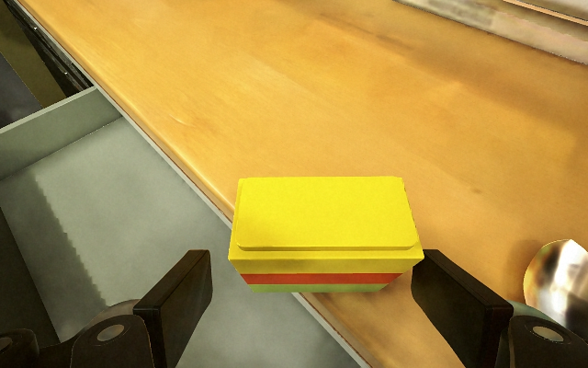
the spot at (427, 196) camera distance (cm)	16
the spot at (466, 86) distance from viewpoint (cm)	22
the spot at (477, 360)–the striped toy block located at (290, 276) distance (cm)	6
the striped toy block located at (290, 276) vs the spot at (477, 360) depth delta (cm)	4
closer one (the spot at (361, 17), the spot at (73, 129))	spot at (361, 17)
